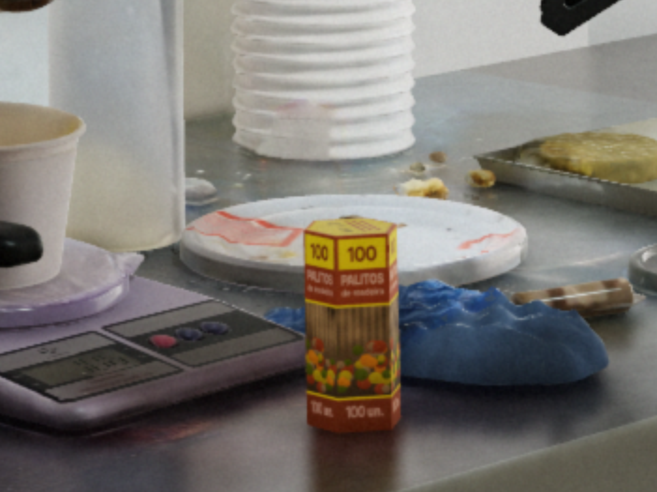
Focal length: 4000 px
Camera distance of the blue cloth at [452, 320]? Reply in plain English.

The blue cloth at [452, 320] appears at a camera distance of 1.73 m.

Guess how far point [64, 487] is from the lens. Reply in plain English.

The scene depth at point [64, 487] is 1.57 m.

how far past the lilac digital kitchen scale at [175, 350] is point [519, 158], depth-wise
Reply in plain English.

The depth gap between the lilac digital kitchen scale at [175, 350] and the farther point [519, 158] is 0.44 m.

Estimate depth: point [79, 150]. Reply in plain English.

The camera is separated from point [79, 150] by 1.96 m.

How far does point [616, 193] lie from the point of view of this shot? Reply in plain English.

Point [616, 193] is at a depth of 2.06 m.

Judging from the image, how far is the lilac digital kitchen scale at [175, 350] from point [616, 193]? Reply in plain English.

The distance of the lilac digital kitchen scale at [175, 350] from point [616, 193] is about 0.42 m.

